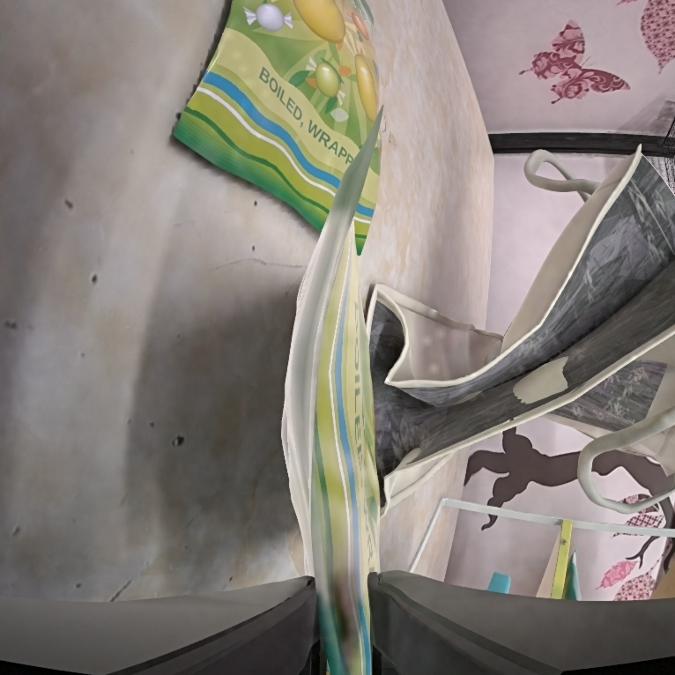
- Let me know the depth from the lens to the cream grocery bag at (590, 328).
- 255 mm
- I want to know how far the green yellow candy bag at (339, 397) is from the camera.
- 69 mm
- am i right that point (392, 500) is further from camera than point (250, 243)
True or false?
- True
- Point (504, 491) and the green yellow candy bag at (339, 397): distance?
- 685 mm
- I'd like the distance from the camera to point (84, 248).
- 95 mm
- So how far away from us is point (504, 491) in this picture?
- 640 mm
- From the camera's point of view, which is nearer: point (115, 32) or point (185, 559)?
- Point (115, 32)
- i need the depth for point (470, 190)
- 499 mm
